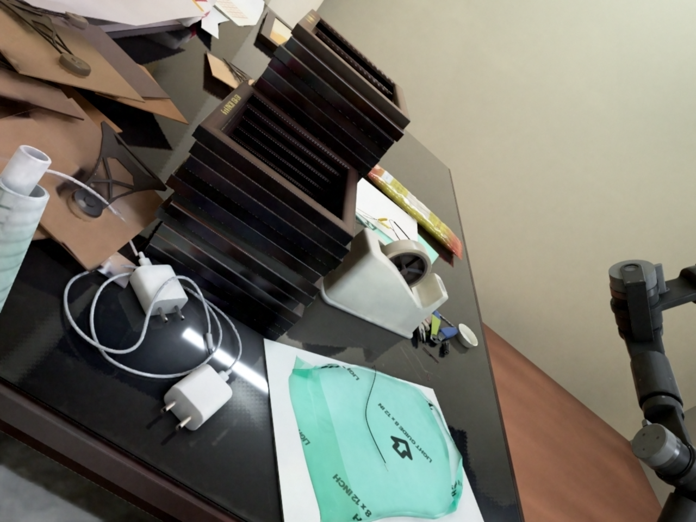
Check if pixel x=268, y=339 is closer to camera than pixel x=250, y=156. no
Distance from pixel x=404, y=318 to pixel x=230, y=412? 373mm
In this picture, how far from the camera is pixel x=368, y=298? 728mm
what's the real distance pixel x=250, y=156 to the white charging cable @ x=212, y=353 203mm
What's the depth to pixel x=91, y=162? 500mm
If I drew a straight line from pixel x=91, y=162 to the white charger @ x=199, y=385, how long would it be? 263mm
